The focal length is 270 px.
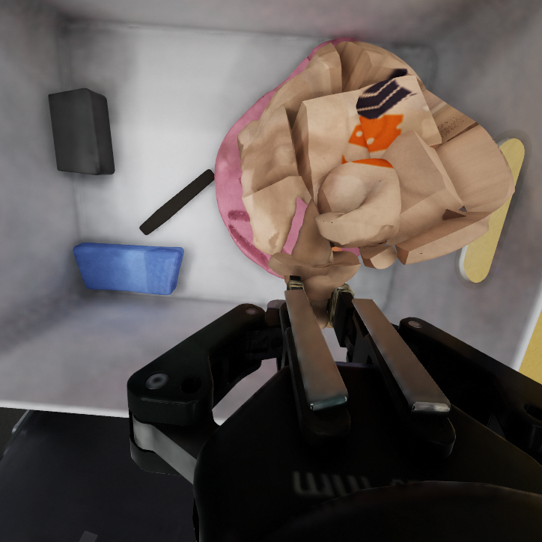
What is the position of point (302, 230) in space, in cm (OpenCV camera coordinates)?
(2.1, -2.8, 16.8)

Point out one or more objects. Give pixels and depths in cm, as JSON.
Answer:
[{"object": "dark gray eraser", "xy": [78, 126], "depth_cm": 23.6}, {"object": "blue sponge", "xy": [137, 266], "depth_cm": 29.2}]

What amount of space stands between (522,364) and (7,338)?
1.797ft

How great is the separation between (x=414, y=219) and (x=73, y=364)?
0.265 m

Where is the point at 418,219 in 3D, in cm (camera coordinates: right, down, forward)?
(8.7, -3.2, 15.3)

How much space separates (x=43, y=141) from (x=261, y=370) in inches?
11.12

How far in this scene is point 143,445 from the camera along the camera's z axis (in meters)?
0.081

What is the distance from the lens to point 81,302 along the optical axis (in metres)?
0.302

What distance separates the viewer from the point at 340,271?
150 mm

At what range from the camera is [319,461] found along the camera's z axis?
0.216ft

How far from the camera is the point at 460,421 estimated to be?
0.257 feet

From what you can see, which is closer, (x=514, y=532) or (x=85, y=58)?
(x=514, y=532)

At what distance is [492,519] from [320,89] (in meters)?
0.208

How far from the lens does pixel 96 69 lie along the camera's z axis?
9.47 inches

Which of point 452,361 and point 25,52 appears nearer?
point 452,361

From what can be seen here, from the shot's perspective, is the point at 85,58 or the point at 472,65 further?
the point at 85,58

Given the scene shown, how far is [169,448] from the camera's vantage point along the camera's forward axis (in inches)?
3.01

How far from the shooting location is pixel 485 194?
145 mm
